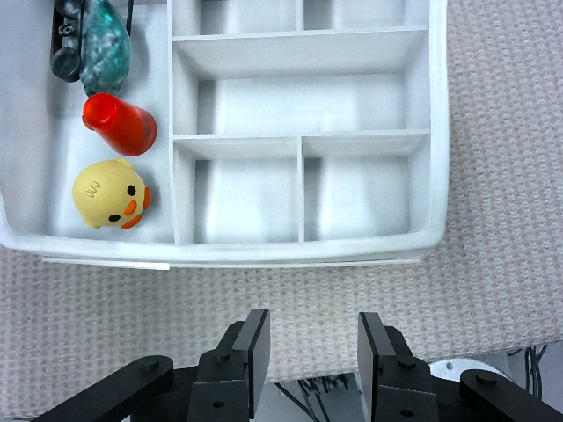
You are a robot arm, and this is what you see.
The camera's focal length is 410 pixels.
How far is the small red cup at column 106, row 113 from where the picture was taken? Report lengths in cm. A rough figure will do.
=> roughly 19 centimetres
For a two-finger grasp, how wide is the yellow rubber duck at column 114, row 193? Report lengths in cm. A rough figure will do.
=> roughly 3 centimetres
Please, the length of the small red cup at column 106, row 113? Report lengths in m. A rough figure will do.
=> roughly 0.04 metres
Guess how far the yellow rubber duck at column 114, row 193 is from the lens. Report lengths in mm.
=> roughly 194 millimetres
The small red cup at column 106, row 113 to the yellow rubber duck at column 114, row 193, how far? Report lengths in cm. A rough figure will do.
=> roughly 4 centimetres
